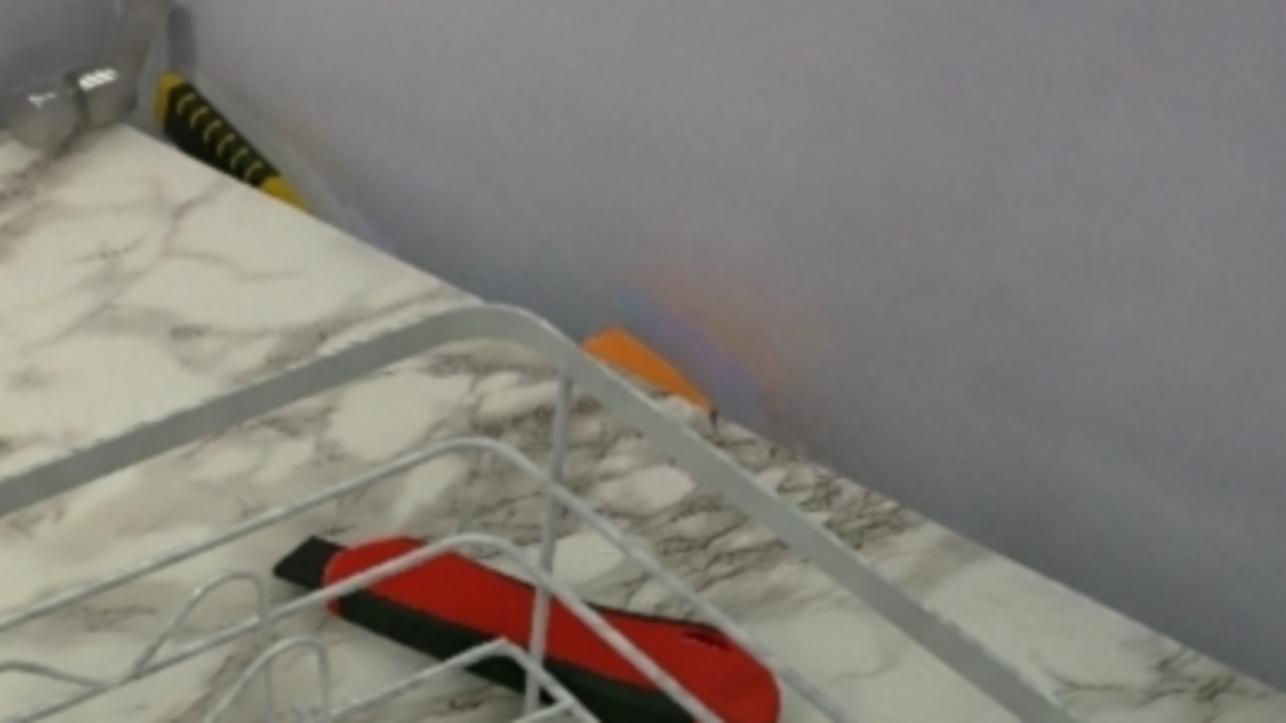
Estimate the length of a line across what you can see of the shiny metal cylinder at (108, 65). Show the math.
Real size ≈ 8.4 cm
Edges: (28, 146), (173, 1)
Size in pixels = √((173 − 28)² + (146 − 1)²) = 205 px
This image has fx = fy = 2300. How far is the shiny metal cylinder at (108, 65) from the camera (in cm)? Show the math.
Distance = focal length × real size ÷ size in pixels = 2300 × 8.4 ÷ 205 = 94.2 cm
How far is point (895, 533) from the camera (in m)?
0.696
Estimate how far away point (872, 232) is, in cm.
72.7
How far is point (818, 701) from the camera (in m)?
0.517
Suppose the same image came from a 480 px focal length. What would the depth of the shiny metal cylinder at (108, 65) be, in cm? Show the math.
Distance = focal length × real size ÷ size in pixels = 480 × 8.4 ÷ 205 = 19.7 cm
